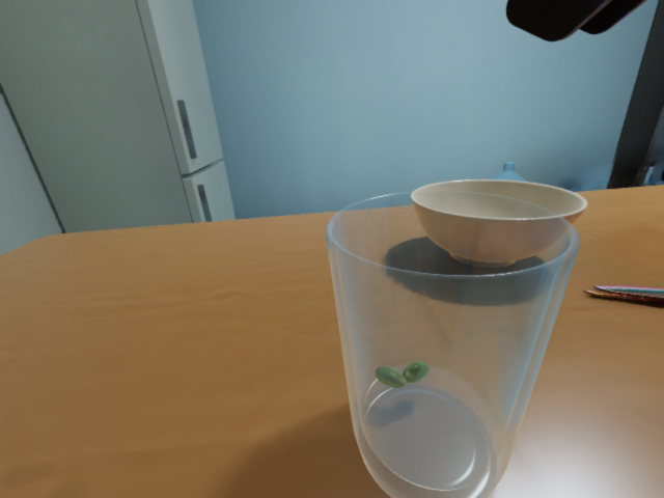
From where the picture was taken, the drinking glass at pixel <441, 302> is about 0.071m away.
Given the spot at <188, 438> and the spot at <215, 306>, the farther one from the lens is the spot at <215, 306>.
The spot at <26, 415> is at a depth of 0.170m.
